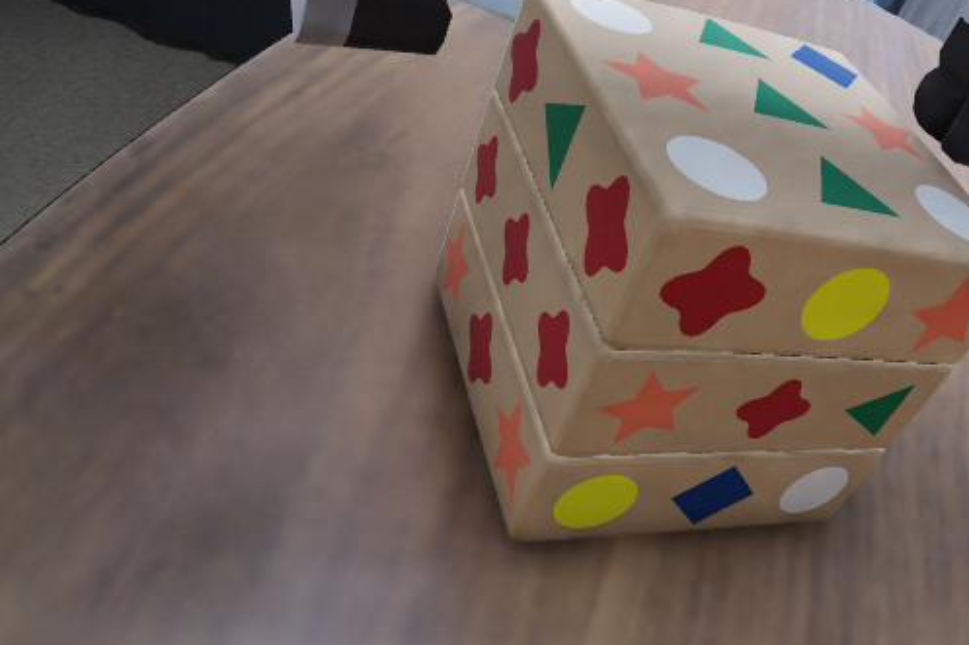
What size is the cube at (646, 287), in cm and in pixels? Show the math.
Real size: about 7.8 cm
Endpoints: (446, 230), (949, 374)
Apparent size = sqrt((949 - 446)^2 + (374 - 230)^2) = 523 px
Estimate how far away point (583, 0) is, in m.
0.113
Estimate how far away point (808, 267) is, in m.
0.097
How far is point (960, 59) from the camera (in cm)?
12.0
